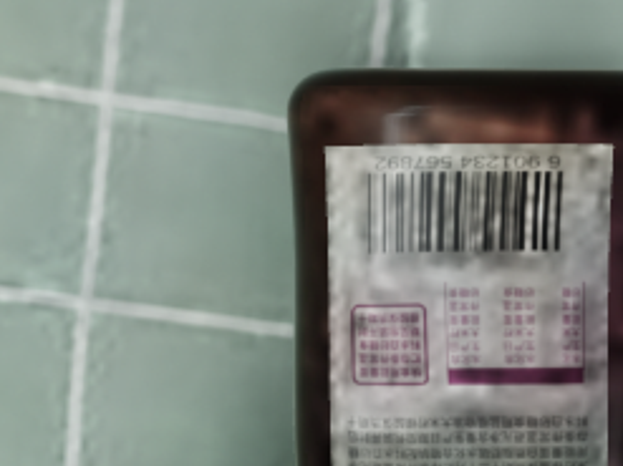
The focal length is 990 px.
Which is the closer of the two, the dark brown bottle at (556, 391) or the spot at pixel (192, 187)? Answer in JSON. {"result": "dark brown bottle at (556, 391)"}
Checking: how far is the spot at pixel (301, 134) from my camera right now (cm)? Answer in JSON. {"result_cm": 14.7}
What's the camera depth reading for the spot at pixel (81, 434) (cm)? Answer in JSON. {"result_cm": 19.9}
Verify: the spot at pixel (71, 303) has smaller depth from the camera than the spot at pixel (319, 376). Answer in JSON. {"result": false}
Give the 3D distance separating the spot at pixel (442, 36) and the dark brown bottle at (556, 391). Measure in cm. Answer in JSON. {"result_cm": 7.1}
Give the depth of the spot at pixel (442, 36) relative to the camera. Measure in cm. Answer in JSON. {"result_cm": 17.9}
